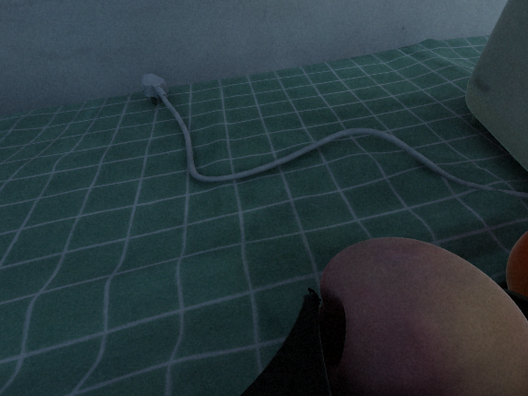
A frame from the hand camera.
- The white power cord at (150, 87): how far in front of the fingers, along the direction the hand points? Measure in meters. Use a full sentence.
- To be level with the white power cord at (150, 87), the gripper must still advance 0.272 meters.
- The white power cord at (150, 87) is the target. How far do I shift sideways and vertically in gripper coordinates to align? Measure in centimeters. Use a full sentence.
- To line the gripper up with the white power cord at (150, 87) in its own frame, it should move 24.5 centimeters left and 14.6 centimeters up.
